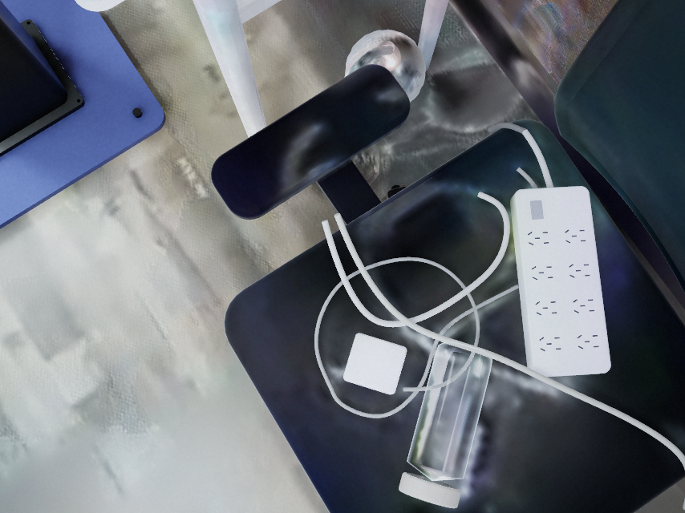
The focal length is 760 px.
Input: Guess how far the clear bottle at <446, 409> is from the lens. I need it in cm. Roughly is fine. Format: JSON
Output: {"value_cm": 82}
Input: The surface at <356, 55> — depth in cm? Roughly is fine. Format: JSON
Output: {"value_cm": 112}
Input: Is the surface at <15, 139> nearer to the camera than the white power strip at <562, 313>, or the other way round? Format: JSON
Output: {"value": "white power strip at <562, 313>"}
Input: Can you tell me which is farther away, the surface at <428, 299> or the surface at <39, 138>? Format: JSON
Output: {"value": "surface at <39, 138>"}
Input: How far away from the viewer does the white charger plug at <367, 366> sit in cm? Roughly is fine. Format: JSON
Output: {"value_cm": 86}
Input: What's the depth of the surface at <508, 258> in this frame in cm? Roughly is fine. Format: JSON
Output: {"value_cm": 91}
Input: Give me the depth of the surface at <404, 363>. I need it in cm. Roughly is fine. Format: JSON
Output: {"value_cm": 89}
